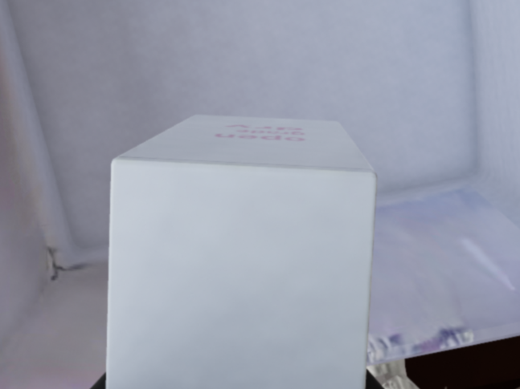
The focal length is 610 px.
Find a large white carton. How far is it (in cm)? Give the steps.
Pixel: (246, 262)
Endpoints: (108, 263), (371, 270)
Apparent size = sqrt((371 - 108)^2 + (270 - 263)^2) = 263 px
Actual size: about 3.3 cm
Depth = focal length * actual size / apparent size = 610 * 3.3 / 263 = 7.7 cm
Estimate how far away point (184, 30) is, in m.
0.324
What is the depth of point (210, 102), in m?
0.331
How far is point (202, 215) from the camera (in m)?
0.076
